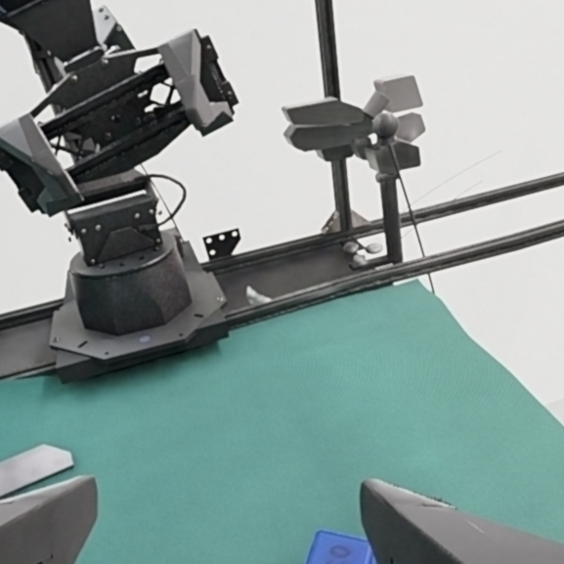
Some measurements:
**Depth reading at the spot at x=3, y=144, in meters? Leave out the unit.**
0.309

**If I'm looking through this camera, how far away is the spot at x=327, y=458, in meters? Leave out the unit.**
0.469

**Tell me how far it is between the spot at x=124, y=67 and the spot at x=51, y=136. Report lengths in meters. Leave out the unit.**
0.067

